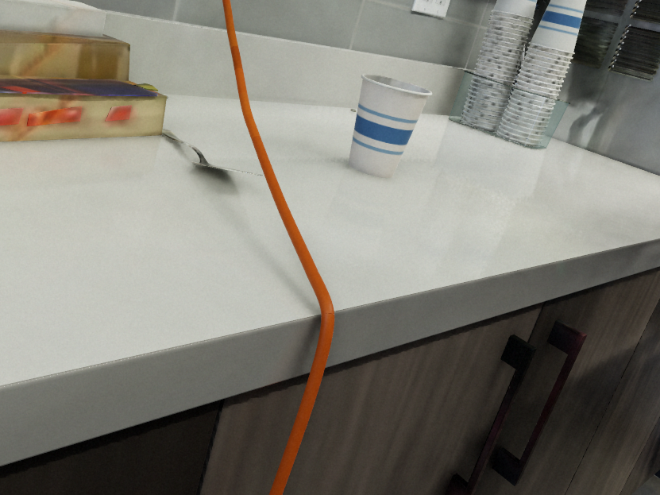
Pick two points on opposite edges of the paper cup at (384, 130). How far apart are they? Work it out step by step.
Actual span: about 13.6 cm
Opposite edges: (373, 176), (397, 79)
Apparent span = sqrt((397 - 373)^2 + (176 - 79)^2) = 100 px
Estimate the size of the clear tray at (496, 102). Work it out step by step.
Actual span: about 21.2 cm
Opposite edges: (456, 94), (556, 127)
Apparent span = sqrt((556 - 456)^2 + (127 - 94)^2) = 105 px
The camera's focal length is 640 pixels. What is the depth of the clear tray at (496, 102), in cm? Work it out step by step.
Distance from the camera = focal length * actual span / apparent span = 640 * 21.2 / 105 = 129.2 cm
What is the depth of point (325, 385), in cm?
49.5
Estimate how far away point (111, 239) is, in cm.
47.3
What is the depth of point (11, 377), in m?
0.31
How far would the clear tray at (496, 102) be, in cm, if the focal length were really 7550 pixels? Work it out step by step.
Distance from the camera = focal length * actual span / apparent span = 7550 * 21.2 / 105 = 1524.4 cm
